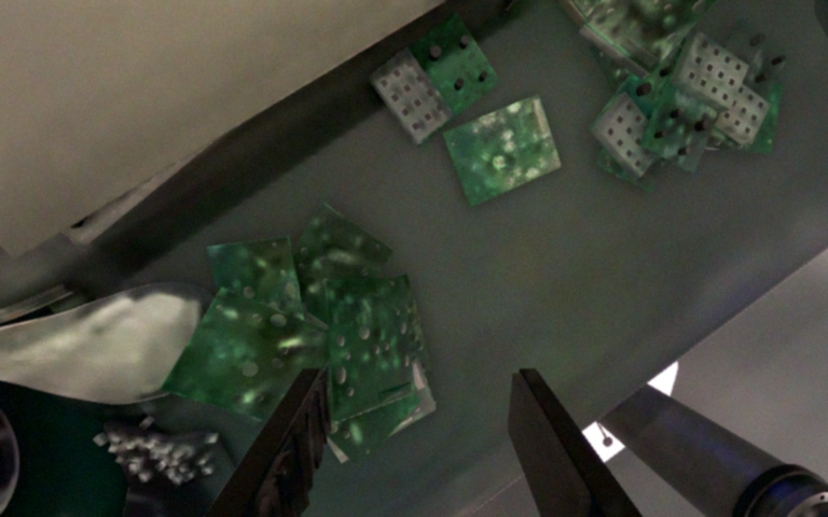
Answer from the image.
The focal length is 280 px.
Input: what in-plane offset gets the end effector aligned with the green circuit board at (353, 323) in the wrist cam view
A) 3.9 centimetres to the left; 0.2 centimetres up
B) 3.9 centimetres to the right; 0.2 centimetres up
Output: A)
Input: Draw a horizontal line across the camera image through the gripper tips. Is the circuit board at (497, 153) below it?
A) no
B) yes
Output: A)
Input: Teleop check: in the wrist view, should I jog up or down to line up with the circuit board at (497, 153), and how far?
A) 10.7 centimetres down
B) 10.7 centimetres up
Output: B)
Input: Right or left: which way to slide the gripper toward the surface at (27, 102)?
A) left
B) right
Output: A)
